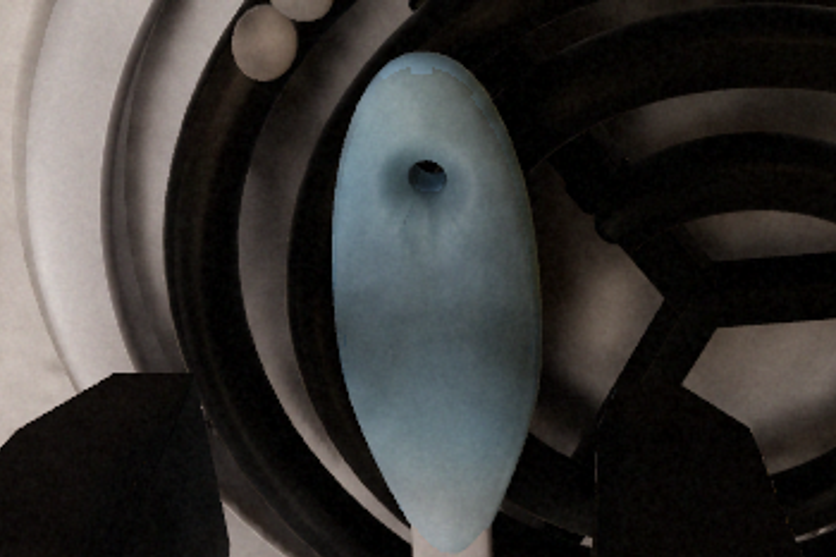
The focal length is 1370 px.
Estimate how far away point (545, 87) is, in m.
0.117
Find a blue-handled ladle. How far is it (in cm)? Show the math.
Location: (435, 292)
Edge pixels: (341, 370), (539, 370)
Span in pixels = 539 - 341 = 198 px
True span ≈ 1.9 cm
Depth = focal length × true span / span in pixels = 1370 × 1.9 / 198 = 13.1 cm
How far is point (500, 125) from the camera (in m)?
0.112
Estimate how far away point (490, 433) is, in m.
0.131
